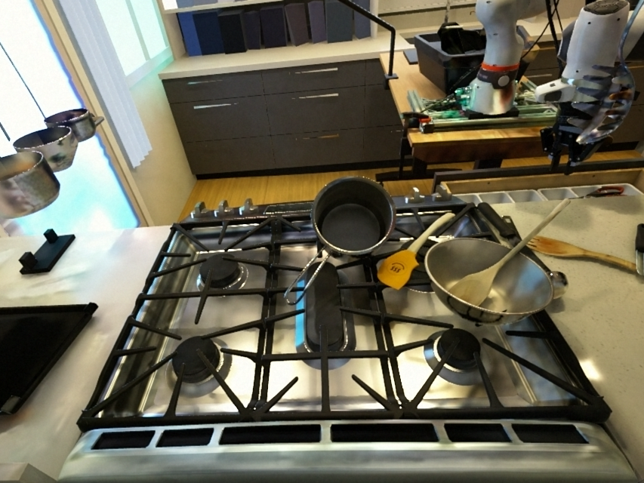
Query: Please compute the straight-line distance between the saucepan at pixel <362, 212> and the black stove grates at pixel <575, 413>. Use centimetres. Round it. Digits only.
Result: 50
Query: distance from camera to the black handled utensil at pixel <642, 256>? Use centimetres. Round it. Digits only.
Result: 76
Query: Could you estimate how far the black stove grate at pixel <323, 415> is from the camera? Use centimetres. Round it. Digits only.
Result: 50
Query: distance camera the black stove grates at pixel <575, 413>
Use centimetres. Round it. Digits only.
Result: 50
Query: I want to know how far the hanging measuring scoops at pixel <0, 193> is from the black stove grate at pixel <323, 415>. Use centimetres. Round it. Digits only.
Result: 48
